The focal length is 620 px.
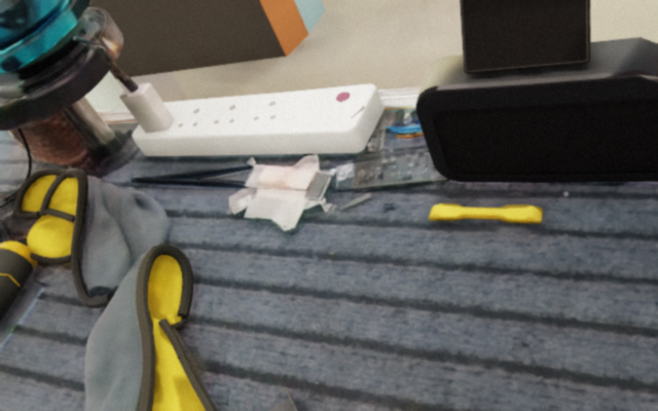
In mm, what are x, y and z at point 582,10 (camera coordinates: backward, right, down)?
(-367, 151, -116)

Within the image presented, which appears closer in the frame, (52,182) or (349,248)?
(349,248)

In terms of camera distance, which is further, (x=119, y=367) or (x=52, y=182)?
(x=52, y=182)

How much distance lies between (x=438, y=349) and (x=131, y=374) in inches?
8.18

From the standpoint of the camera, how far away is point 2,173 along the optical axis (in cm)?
75.8

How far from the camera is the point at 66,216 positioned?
53.0 centimetres

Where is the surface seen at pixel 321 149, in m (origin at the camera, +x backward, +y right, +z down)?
(-0.554, -0.007, -0.050)

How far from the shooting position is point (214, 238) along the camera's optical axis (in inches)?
21.27

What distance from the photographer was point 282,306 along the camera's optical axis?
0.462 m

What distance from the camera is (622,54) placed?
14.88 inches

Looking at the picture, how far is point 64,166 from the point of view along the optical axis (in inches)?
28.18

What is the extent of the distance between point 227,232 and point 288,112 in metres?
0.126

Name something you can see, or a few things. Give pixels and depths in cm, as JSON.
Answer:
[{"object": "white charger", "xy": [140, 102], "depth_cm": 60.1}, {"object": "white power strip", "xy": [296, 133], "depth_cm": 54.9}, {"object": "grey yellow fabric", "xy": [114, 244], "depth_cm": 52.7}, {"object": "black tweezers", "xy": [174, 180], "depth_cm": 60.7}, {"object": "flat irregular sheet", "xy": [272, 191], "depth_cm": 53.5}]

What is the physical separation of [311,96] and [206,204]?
0.141m

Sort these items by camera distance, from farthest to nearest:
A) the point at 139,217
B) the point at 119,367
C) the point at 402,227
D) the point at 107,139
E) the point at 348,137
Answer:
the point at 107,139
the point at 139,217
the point at 348,137
the point at 402,227
the point at 119,367

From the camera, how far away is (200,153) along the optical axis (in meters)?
0.620

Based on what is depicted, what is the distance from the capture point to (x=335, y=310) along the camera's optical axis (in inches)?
17.43

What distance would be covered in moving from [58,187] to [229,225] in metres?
0.155
